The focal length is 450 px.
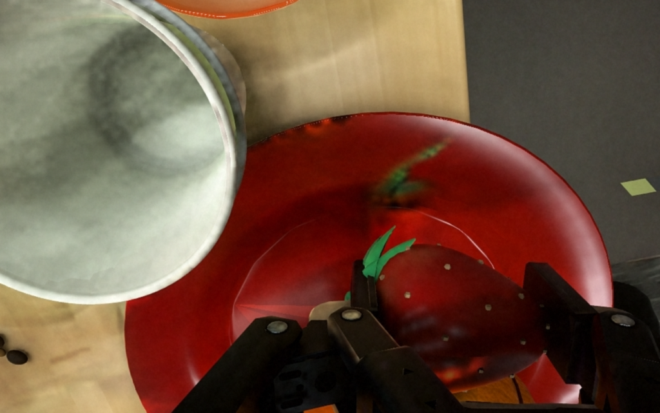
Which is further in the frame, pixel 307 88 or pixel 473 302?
pixel 307 88

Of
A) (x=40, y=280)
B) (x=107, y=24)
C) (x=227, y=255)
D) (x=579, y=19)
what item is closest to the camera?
(x=40, y=280)

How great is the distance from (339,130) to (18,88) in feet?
0.371

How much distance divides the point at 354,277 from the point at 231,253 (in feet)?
0.322

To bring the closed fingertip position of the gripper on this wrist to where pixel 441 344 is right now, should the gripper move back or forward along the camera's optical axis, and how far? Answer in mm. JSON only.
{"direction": "back", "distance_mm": 42}

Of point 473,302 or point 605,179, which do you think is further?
point 605,179

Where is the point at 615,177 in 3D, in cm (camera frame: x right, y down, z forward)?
(84.4, -8.7, 133.3)

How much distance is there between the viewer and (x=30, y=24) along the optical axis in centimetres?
11.7

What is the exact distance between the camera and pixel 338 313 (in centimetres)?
11.4

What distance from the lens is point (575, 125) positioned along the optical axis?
4.139ft

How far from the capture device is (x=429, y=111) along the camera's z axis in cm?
21.5

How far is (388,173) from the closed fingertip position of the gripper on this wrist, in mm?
64

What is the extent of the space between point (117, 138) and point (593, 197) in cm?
146.4

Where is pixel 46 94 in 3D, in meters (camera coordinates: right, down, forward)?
(-0.093, -0.037, 0.148)

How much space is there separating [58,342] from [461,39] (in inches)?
10.50

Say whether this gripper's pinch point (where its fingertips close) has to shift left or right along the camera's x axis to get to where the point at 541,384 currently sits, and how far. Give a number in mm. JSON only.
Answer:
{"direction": "right", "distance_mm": 81}

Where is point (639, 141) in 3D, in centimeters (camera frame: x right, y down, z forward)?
(89.0, -18.6, 129.5)

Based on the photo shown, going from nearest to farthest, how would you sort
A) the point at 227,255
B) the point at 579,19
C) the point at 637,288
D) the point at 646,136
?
the point at 227,255
the point at 579,19
the point at 646,136
the point at 637,288

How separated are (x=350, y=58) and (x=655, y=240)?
1.607 metres

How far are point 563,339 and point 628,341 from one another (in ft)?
0.082

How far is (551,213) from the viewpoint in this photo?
21.6 cm

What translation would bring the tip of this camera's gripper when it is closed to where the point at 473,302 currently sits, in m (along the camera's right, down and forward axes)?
(-0.002, -0.001, -0.039)

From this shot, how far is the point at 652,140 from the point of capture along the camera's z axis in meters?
1.296

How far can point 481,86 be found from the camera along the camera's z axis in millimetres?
1199

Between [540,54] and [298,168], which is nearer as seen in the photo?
[298,168]

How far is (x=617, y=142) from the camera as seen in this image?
1.290 meters

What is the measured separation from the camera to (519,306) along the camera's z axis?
128 millimetres
